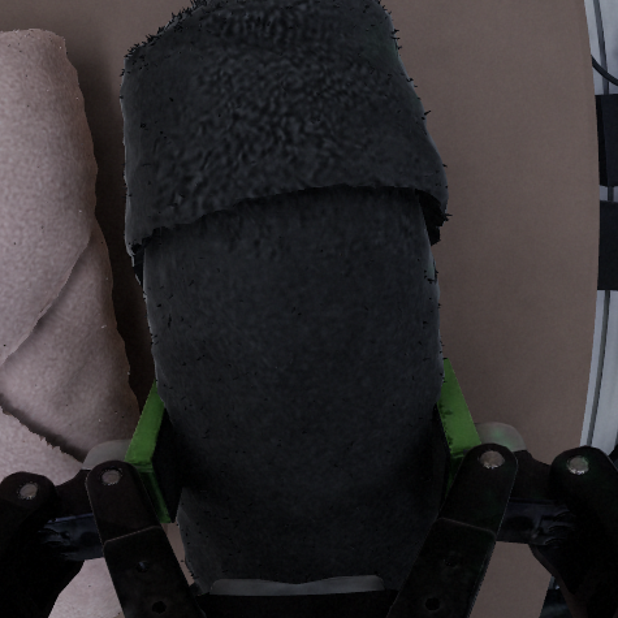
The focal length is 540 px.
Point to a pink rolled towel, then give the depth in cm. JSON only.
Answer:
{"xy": [46, 377], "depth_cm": 15.3}

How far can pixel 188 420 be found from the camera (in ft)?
0.41

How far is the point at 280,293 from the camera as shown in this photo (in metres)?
0.10

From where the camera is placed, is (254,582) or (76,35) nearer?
(254,582)

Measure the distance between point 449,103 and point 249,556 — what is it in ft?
0.53

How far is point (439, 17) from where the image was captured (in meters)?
0.17

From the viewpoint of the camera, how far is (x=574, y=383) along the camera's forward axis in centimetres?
22.6

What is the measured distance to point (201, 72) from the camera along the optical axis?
0.303 ft

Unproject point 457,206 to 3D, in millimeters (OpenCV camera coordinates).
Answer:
(56, -37, 198)

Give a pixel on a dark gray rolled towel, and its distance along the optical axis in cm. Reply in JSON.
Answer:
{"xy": [293, 267], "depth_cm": 10.0}

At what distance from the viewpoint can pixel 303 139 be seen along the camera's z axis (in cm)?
9.3

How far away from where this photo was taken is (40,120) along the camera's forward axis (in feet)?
0.42

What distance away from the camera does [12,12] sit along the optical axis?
0.550ft

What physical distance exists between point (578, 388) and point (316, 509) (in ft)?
0.54

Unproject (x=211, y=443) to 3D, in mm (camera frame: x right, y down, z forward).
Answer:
(-22, 31, 121)

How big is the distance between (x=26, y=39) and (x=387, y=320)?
0.12m

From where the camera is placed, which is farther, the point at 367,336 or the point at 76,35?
the point at 76,35

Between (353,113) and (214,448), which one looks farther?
(214,448)

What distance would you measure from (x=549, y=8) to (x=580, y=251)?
9.8cm
